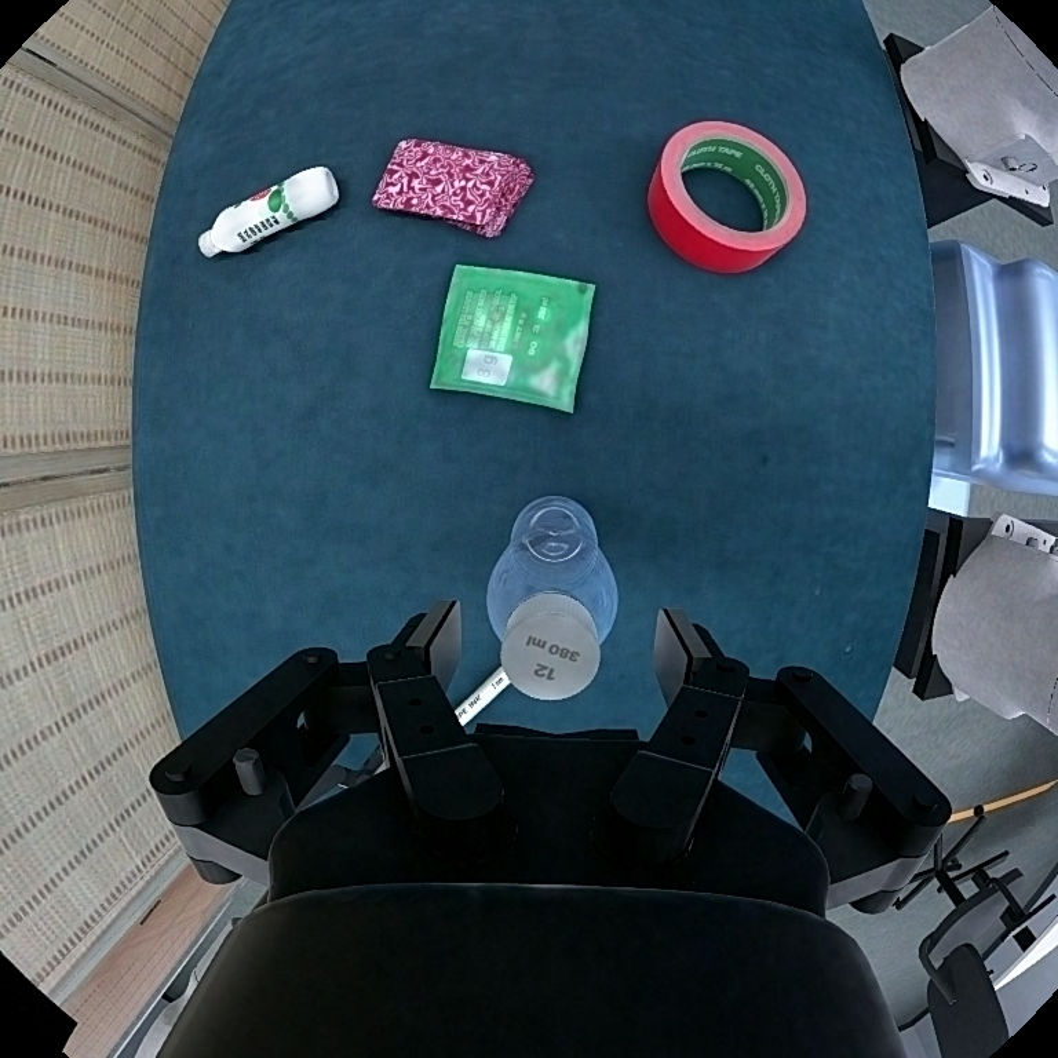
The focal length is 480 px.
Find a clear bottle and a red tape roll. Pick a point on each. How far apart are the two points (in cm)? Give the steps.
Clear bottle: at (555, 524), depth ≈ 22.5 cm
Red tape roll: at (734, 159), depth ≈ 24.6 cm
Offset across the image ≈ 28.7 cm
Depth offset = 24.6 − 22.5 = 2.1 cm
Straight-line distance = √(offset across the image² + depth offset²) = √(28.7² + 2.1²) = 28.8 cm
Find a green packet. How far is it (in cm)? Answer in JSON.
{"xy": [478, 340], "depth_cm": 29.8}
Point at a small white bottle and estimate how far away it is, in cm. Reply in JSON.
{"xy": [296, 201], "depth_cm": 25.9}
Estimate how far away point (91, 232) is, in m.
0.30
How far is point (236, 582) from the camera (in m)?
0.35
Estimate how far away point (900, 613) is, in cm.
32.6
